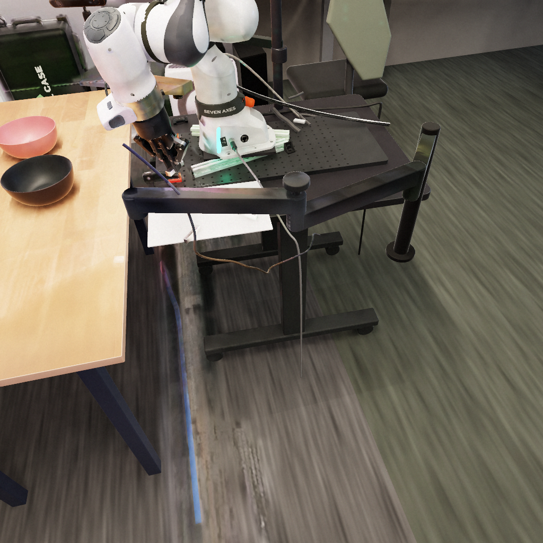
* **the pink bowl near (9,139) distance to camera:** 4 ft
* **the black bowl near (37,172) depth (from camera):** 4 ft
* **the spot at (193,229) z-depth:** 2 ft
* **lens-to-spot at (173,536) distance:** 4 ft
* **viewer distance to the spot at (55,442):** 5 ft
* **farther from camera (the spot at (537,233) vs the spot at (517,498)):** the spot at (537,233)
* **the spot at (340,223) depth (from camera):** 7 ft
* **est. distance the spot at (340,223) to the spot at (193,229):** 5 ft
